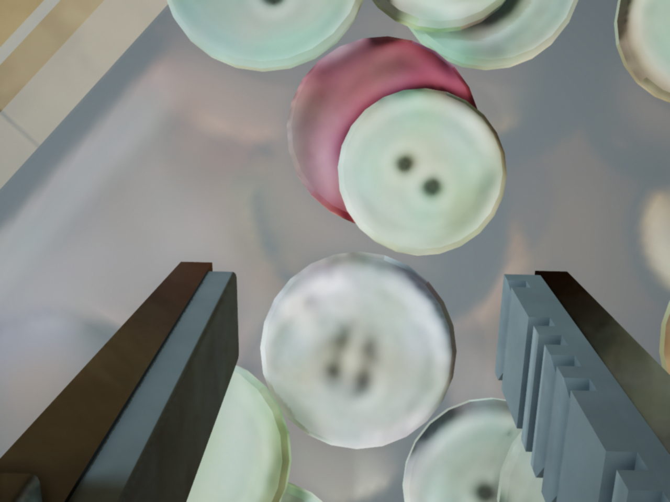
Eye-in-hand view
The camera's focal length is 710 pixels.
How far is point (260, 466) to the loose button at (384, 366)? 20 millimetres.
The loose button at (384, 366) is it farther from camera than point (36, 424)? True or false? True.
From point (425, 210), how far is point (427, 293)? 11 millimetres.
Does the camera see point (200, 352) from a shorter distance than point (427, 293)? True or false? True.
Give me the depth of point (568, 11). 95 millimetres.
Quick sanity check: point (358, 150) more than 200 millimetres out from the camera? True or false? False.
